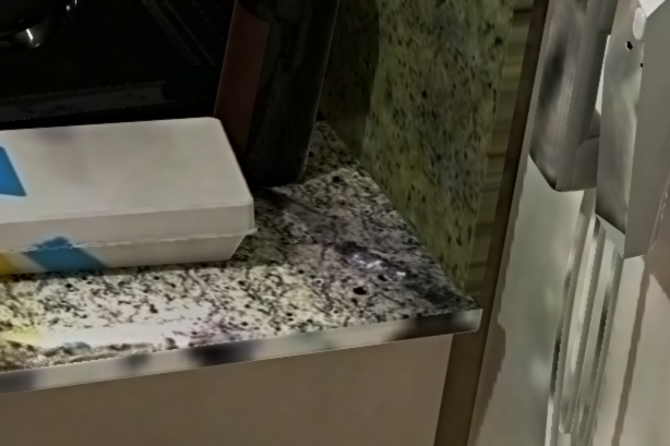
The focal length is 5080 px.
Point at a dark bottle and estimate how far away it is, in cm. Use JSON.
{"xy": [291, 34], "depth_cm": 407.3}
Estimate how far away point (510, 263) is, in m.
4.053
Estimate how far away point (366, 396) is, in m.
4.089
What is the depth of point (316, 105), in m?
4.134
